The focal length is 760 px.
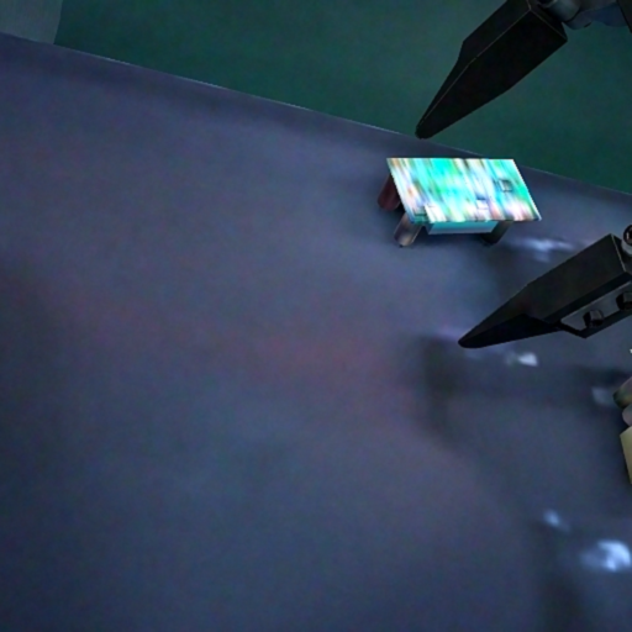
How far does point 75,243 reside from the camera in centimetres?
28.2

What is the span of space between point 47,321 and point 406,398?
0.427ft

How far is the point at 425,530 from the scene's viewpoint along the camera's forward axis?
0.255 m

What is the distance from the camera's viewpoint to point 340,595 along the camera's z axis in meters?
0.236

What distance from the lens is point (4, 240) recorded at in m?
0.275

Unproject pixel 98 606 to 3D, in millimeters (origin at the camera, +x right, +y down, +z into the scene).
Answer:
(-62, 83, 217)

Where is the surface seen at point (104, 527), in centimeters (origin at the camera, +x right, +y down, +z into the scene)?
(-6.4, 6.4, 22.9)

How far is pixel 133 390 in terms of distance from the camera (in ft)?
0.839

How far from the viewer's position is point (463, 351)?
0.983 ft

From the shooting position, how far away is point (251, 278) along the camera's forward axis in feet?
0.961

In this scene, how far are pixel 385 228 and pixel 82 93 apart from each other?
0.463ft

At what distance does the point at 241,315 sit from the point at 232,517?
7.6 centimetres

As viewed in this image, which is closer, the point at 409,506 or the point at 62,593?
the point at 62,593

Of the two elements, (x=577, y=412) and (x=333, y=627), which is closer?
(x=333, y=627)

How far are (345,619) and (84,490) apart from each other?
89 mm

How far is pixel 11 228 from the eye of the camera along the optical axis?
0.913 feet

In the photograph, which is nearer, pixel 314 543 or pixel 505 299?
pixel 314 543
